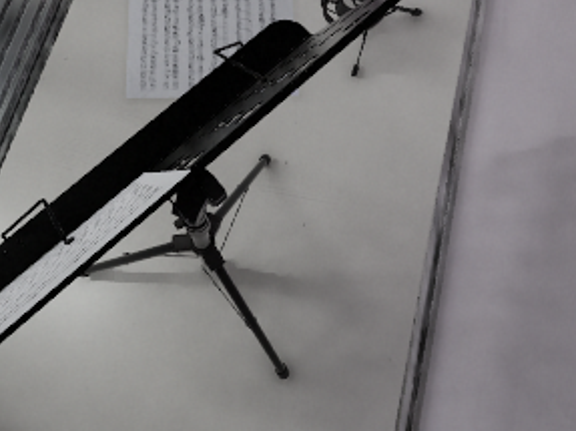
Along the camera's viewing axis, the black music stand located at (290,43) is 589 mm out.
The range from the camera to the spot at (97,125) is 1017 mm.
From where the picture was taken, the spot at (456,71) is about 1096 mm away.
The z-distance from the camera to the spot at (59,361) is 950 mm.
distance from the black music stand located at (290,43) to the spot at (456,71) is roughly 592 mm
